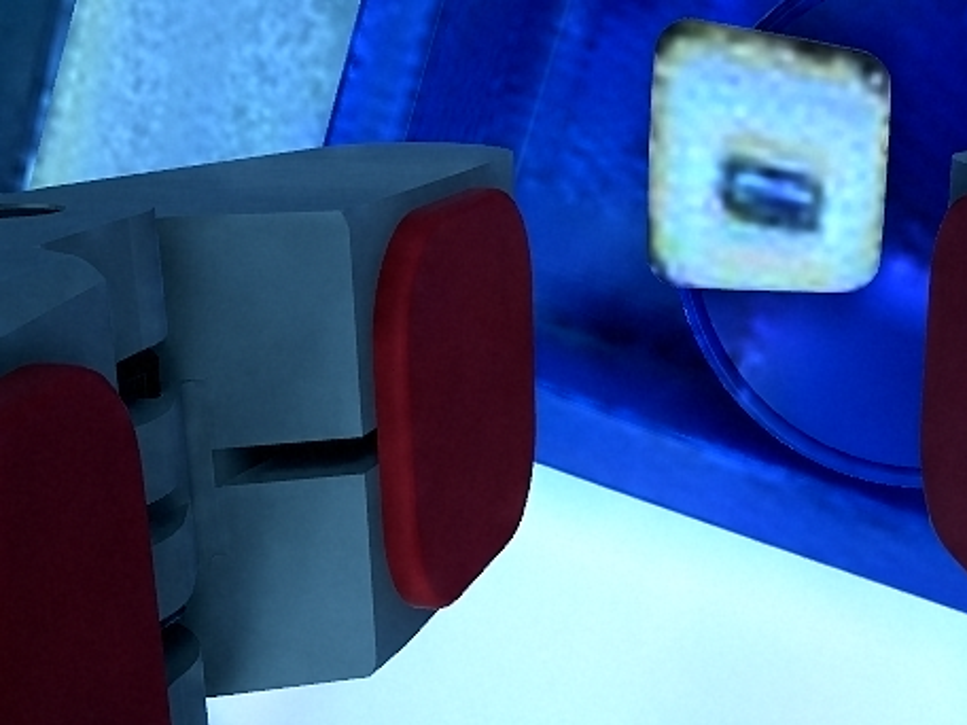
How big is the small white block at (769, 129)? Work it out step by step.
Actual size ≈ 3.0 cm
Opposite edges: (761, 290), (774, 31)
Apparent size = √((774 − 761)² + (290 − 31)²) = 259 px
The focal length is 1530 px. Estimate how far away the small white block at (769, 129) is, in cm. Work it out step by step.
Distance from the camera = focal length × actual size ÷ apparent size = 1530 × 3.0 ÷ 259 = 17.7 cm
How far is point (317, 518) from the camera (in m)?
0.107
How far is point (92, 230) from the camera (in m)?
0.084
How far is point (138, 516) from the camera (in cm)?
7.3
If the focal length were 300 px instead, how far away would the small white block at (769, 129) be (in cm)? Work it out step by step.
Distance from the camera = focal length × actual size ÷ apparent size = 300 × 3.0 ÷ 259 = 3.5 cm
